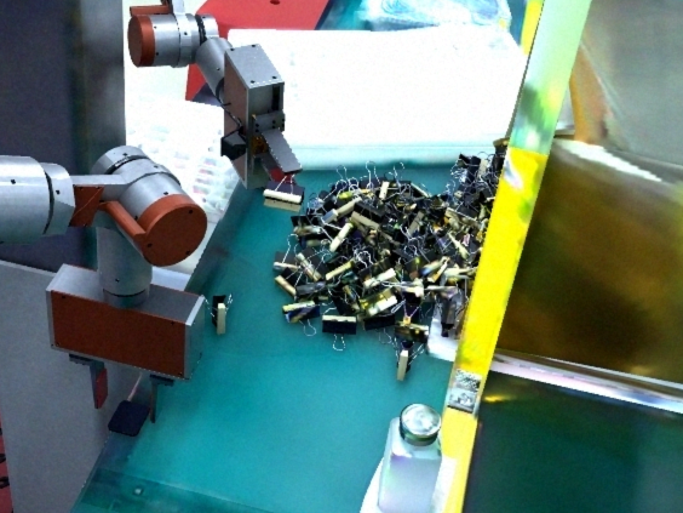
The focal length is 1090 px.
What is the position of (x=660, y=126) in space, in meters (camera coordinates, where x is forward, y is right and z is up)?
(1.176, 0.344, 0.140)

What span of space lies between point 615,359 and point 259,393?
16.76 inches

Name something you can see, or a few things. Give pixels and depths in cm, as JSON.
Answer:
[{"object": "yellow post", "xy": [564, 21], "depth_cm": 97.9}, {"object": "binder clip", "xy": [376, 217], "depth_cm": 144.3}]

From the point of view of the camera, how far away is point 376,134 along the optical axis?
5.189 ft

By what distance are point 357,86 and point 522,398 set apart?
23.66 inches

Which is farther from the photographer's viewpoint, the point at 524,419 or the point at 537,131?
the point at 524,419

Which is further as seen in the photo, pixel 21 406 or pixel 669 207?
pixel 21 406

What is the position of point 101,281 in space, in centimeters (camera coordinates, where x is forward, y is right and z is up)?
(104.9, -23.3, -2.5)

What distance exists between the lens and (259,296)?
1.380 metres

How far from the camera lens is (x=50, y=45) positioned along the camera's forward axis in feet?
3.273

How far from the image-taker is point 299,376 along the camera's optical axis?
1.282 m

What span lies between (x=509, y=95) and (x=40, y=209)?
39.59 inches

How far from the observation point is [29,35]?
996 mm

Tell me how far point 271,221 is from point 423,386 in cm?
34.7

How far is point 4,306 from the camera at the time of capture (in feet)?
4.001

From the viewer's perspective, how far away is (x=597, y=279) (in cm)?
123.0

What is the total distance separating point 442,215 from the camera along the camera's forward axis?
1.464 metres

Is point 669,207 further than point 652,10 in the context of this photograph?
No
